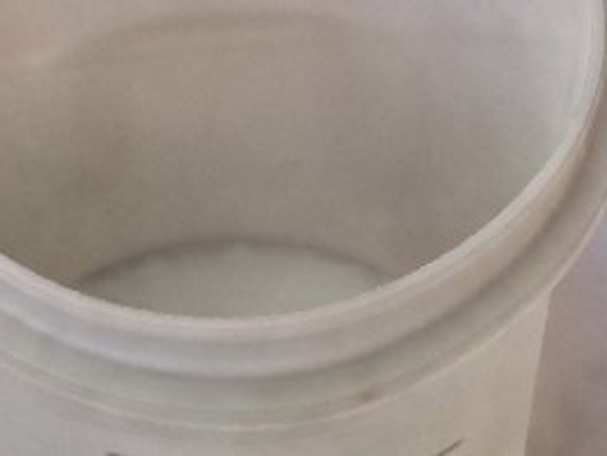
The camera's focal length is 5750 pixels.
Are the camera and pixel [317, 248] separated by more than 5 metres?
(a) No
(b) Yes
-> a
Please compute the straight-line distance between pixel [218, 443] and pixel [353, 228].
(a) 0.74 metres
(b) 0.18 metres
(c) 0.09 metres
(d) 0.36 metres
-> d
What depth would a depth sensor at the camera report for pixel [184, 326]?
(a) 1.09 metres
(b) 0.52 metres
(c) 2.30 metres
-> c
Camera-wise, pixel [427, 326] or pixel [353, 228], which is closer?
(a) pixel [427, 326]
(b) pixel [353, 228]
-> a
